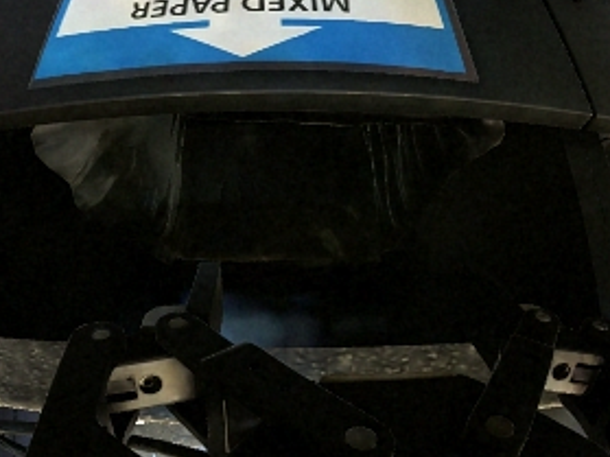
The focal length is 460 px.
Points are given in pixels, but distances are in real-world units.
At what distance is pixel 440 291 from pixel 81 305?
422 mm

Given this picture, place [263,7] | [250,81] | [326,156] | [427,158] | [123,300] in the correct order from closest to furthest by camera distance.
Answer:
[250,81] → [263,7] → [427,158] → [123,300] → [326,156]

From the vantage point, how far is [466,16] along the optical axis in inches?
11.70

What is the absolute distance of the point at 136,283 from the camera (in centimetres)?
68.5

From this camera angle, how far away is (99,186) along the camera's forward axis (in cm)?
40.7

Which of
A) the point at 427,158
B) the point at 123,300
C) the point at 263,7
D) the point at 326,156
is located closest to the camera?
the point at 263,7

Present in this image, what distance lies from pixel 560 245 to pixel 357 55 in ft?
0.620

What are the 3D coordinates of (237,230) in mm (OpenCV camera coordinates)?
(-98, 3, 665)

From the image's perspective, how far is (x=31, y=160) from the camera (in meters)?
0.362

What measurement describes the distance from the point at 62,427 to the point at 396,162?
509 mm

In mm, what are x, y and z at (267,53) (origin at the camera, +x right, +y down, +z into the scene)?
(-21, -106, 267)

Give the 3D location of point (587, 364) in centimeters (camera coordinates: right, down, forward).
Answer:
(8.2, 3.7, 11.3)

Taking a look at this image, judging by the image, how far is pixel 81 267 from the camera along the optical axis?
0.476 meters

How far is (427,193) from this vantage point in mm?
481

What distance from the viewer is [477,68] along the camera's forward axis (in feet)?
0.910

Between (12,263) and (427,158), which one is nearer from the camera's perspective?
(12,263)

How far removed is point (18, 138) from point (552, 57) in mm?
427

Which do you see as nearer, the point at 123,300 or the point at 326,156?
the point at 123,300

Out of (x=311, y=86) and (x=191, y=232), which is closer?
(x=311, y=86)

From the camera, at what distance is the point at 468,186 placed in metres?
0.462

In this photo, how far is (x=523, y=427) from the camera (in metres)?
0.072

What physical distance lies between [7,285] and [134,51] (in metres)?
0.214

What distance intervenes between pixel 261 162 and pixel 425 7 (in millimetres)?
431
